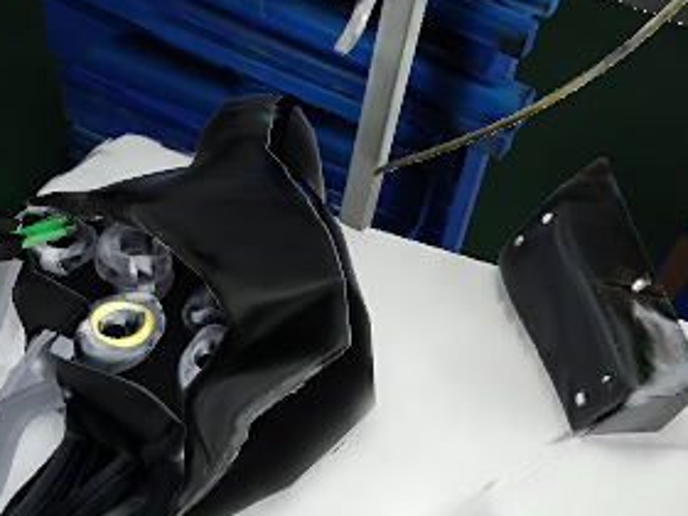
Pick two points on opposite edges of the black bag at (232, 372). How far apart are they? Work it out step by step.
Real size ≈ 35.7 cm
Edge pixels: (138, 177), (290, 491)
Apparent size = √((290 - 138)² + (491 - 177)²) = 349 px
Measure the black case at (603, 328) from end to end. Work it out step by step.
Real size ≈ 30.5 cm
Edge pixels: (545, 202), (651, 432)
Apparent size = √((651 - 545)² + (432 - 202)²) = 253 px
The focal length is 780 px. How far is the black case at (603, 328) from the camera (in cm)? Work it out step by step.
Depth = focal length × real size / apparent size = 780 × 30.5 / 253 = 94.0 cm
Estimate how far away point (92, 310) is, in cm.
82.9
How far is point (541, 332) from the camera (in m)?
0.94
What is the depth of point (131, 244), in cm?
88.9
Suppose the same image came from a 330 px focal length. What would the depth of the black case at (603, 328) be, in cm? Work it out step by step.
Depth = focal length × real size / apparent size = 330 × 30.5 / 253 = 39.8 cm
